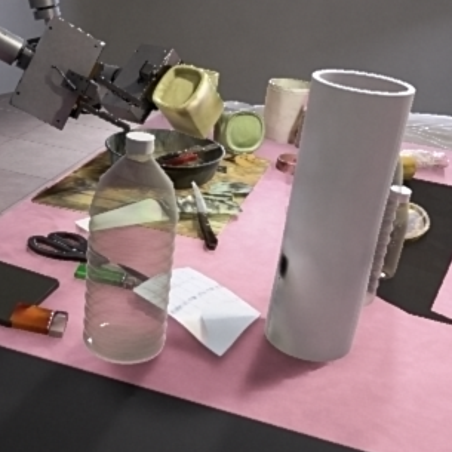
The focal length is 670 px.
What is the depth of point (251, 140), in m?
1.374
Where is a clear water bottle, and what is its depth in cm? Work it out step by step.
Position in the image: (117, 295)
Edge pixels: (117, 362), (140, 154)
Size in pixels = √((140 - 117)² + (362 - 154)²) = 209 px
Real size ≈ 21.7 cm
Depth = focal length · real size / size in pixels = 670 · 21.7 / 209 = 69.6 cm
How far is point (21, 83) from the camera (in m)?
0.963
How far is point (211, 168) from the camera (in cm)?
117.3
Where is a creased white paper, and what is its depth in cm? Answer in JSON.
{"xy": [191, 291], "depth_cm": 82.1}
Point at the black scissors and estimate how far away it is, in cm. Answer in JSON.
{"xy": [54, 242], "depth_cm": 91.7}
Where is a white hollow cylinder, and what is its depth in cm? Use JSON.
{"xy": [354, 160], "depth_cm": 64.5}
